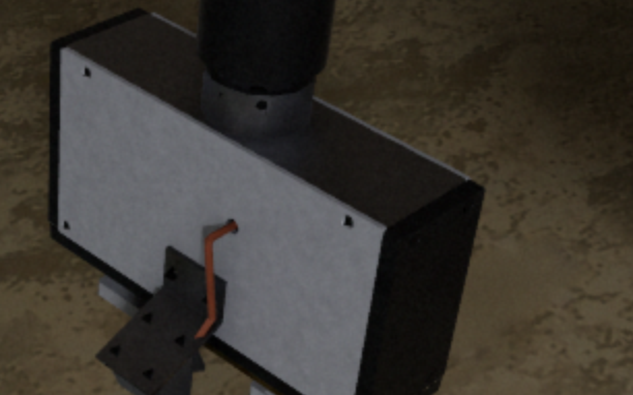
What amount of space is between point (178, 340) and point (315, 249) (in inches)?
2.66

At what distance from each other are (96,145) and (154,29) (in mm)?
46

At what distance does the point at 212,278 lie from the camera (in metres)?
0.473

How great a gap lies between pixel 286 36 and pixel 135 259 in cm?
11.5

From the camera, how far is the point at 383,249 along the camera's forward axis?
430mm

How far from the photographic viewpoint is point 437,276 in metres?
0.455

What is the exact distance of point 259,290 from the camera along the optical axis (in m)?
0.474

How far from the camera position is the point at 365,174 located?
17.75 inches

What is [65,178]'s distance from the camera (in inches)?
20.60

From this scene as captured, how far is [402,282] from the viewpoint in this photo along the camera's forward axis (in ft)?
1.437

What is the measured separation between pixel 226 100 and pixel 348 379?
9.6 centimetres

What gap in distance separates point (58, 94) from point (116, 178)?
3.6cm

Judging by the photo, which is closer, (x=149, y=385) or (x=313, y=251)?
(x=313, y=251)

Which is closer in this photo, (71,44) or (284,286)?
(284,286)

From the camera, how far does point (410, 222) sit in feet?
1.418

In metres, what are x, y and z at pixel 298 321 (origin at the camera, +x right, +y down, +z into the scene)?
(-0.006, 0.040, 0.467)

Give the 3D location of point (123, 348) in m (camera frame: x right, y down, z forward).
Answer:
(-0.065, 0.051, 0.491)

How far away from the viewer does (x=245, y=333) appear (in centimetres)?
48.7

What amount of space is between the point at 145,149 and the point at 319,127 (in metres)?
0.060

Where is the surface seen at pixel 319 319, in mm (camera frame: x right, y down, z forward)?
(1, 38, 460)

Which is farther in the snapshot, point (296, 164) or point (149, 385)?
point (149, 385)
